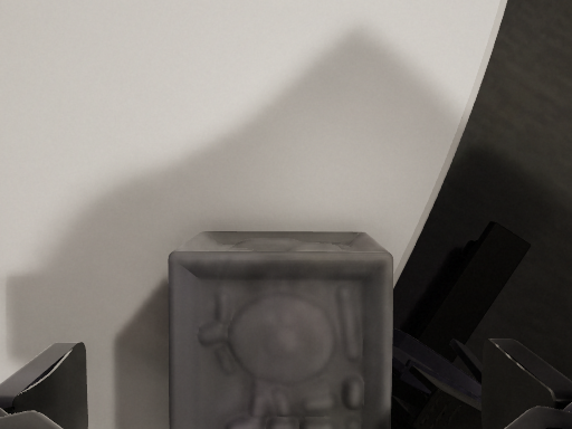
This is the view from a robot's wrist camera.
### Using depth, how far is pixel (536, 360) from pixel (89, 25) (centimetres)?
Around 16.3 cm.

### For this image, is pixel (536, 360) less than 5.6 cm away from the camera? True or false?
False.

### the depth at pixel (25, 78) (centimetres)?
Around 20.7 cm.

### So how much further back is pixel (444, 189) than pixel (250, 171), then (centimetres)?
Around 74.8 cm.

